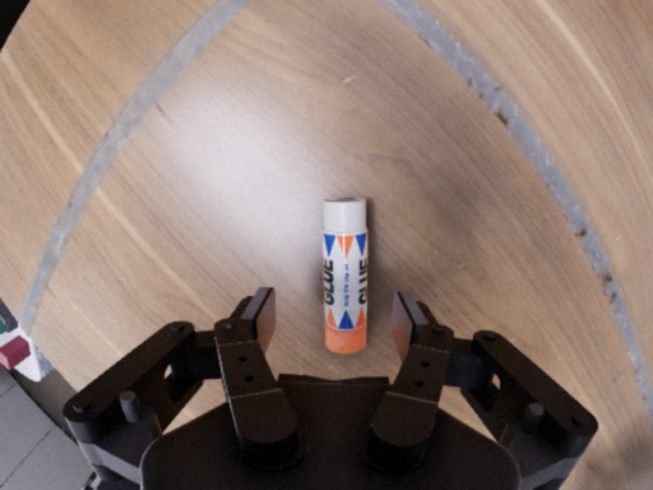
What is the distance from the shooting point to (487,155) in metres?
0.191

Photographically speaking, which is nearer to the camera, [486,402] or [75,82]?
[486,402]

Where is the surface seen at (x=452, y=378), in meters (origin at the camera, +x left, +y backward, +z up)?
(-0.045, -0.104, -0.048)

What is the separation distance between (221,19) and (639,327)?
0.463 metres

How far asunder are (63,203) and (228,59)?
18.0cm

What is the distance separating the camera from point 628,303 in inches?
8.40

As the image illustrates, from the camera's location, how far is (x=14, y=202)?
209 mm

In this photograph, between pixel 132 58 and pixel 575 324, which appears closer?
pixel 132 58

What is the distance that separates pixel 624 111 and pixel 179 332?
0.336 m

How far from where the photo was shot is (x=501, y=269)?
0.209 metres

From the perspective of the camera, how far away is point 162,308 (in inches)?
8.89

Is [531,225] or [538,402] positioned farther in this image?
[531,225]

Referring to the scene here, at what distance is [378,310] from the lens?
0.219 metres

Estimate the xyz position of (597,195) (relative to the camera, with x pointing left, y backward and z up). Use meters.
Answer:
(-0.213, -0.192, 0.039)

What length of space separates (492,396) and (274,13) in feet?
0.776

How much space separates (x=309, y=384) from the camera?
81 mm

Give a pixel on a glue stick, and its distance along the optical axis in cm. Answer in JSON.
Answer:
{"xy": [342, 289], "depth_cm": 18.7}

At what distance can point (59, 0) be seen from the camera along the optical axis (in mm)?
162
